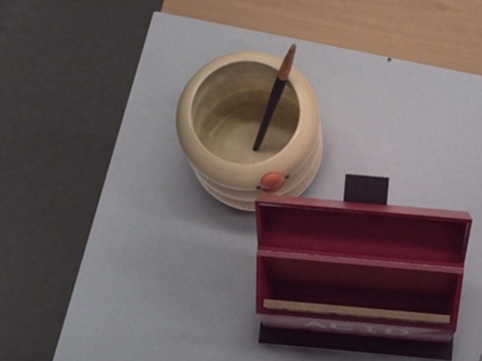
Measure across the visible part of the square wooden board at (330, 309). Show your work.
Real span ≈ 12.6 cm
Endpoints: (263, 303), (449, 320)
Span in the image = √((449 - 263)² + (320 - 303)²) = 187 px
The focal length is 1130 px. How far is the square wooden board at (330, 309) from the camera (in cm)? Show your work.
Depth = focal length × real span / span in the image = 1130 × 12.6 / 187 = 76.1 cm
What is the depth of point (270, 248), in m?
0.772
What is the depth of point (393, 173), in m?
0.898
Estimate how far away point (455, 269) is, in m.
0.767
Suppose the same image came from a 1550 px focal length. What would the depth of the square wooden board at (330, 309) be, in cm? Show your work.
Depth = focal length × real span / span in the image = 1550 × 12.6 / 187 = 104.4 cm
